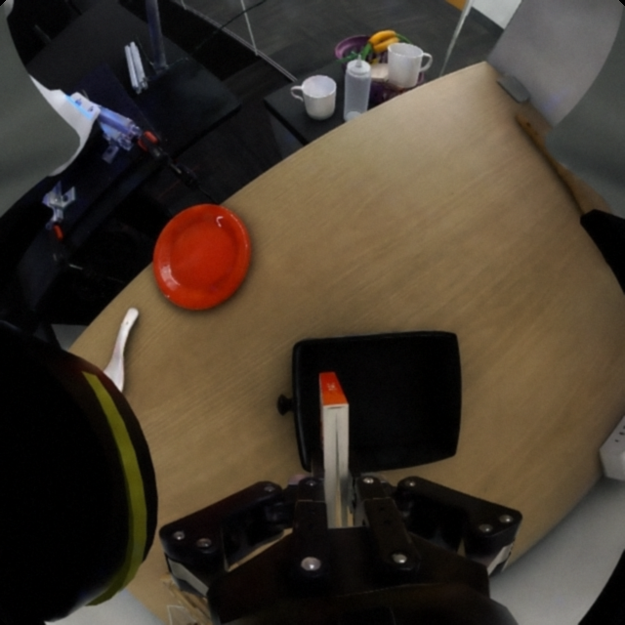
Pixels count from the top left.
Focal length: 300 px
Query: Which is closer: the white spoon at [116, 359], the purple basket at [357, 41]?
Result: The white spoon
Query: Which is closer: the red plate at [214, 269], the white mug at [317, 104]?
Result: The red plate
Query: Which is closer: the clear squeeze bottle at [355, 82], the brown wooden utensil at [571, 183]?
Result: The brown wooden utensil
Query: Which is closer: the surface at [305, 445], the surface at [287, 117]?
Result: The surface at [305, 445]
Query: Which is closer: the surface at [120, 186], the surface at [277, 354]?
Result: The surface at [277, 354]
